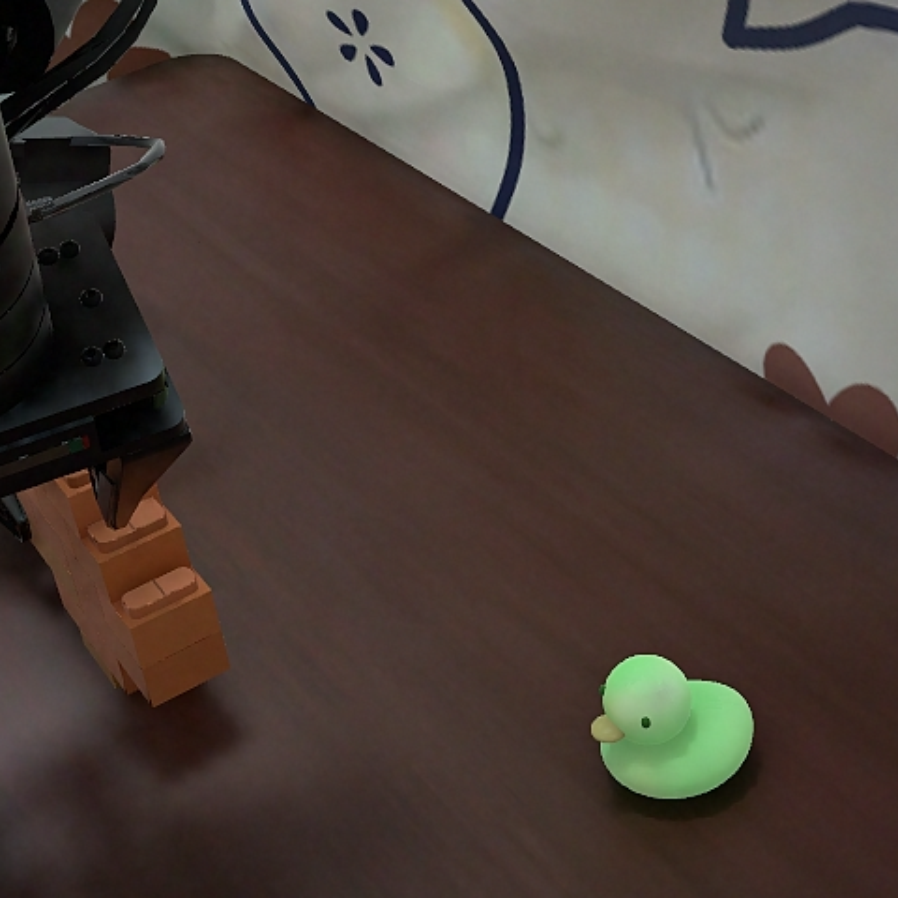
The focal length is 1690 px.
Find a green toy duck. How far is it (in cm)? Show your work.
Pixel: (678, 715)
Opposite edges: (602, 704), (740, 765)
Apparent span = √((740 - 602)² + (765 - 704)²) = 151 px
Physical span ≈ 5.0 cm
Depth = focal length · physical span / apparent span = 1690 · 5.0 / 151 = 56.0 cm
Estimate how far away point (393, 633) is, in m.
0.645
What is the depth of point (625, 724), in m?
0.544
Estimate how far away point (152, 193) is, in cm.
96.6
